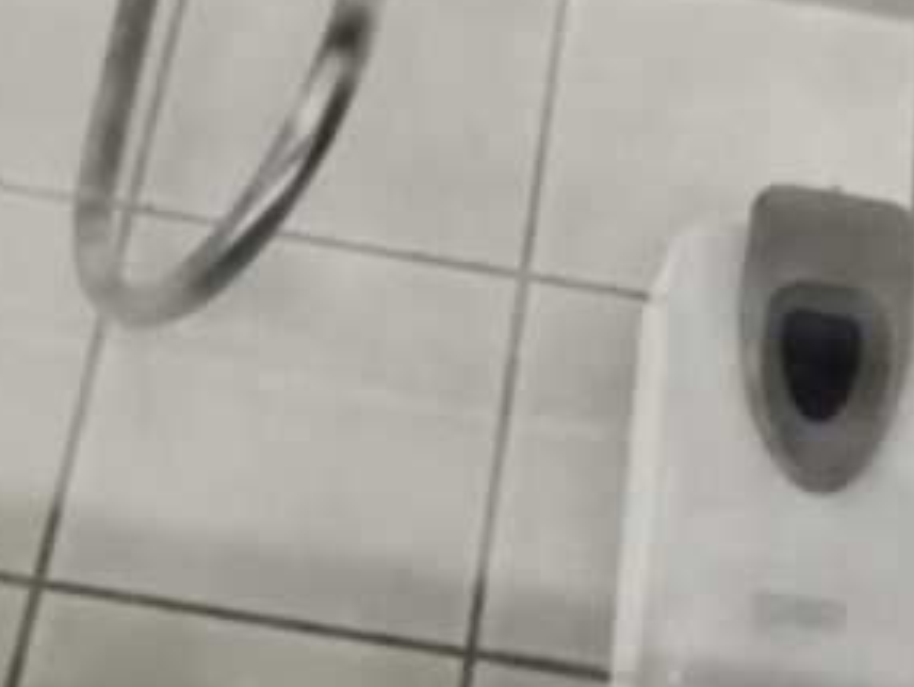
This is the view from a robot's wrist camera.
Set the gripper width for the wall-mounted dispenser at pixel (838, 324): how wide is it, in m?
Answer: That'd be about 0.077 meters.
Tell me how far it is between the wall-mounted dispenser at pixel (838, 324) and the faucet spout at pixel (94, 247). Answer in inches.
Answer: Roughly 12.6 inches.
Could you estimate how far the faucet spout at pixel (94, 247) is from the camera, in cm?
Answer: The depth is 64.0 centimeters.
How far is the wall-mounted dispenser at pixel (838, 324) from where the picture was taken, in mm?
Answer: Depth: 646 millimeters.
